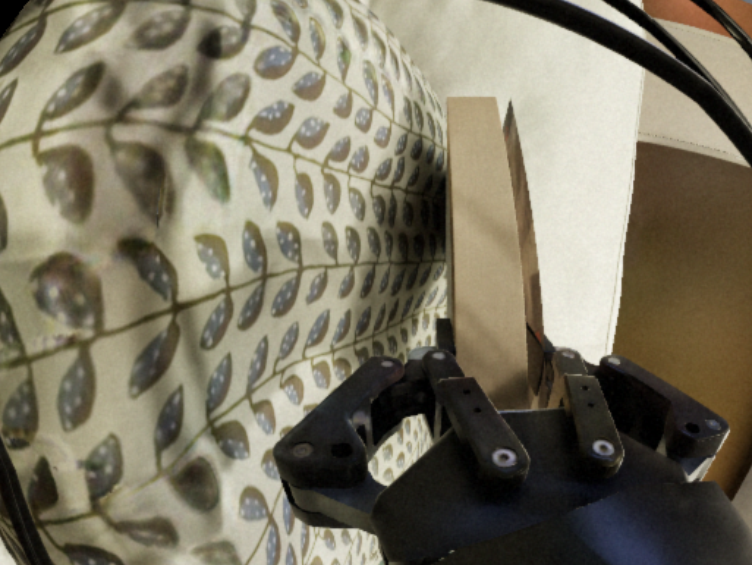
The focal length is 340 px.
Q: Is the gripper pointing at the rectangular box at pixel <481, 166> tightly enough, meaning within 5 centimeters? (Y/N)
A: N
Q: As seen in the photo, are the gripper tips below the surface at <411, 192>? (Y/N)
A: Y.
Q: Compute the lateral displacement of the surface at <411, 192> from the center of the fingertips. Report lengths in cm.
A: Close to 3.8 centimeters left.
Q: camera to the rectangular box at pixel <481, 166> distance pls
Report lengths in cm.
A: It's roughly 15.5 centimeters from the lens.
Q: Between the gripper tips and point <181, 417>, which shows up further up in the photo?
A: In the photo, the gripper tips appear further up.
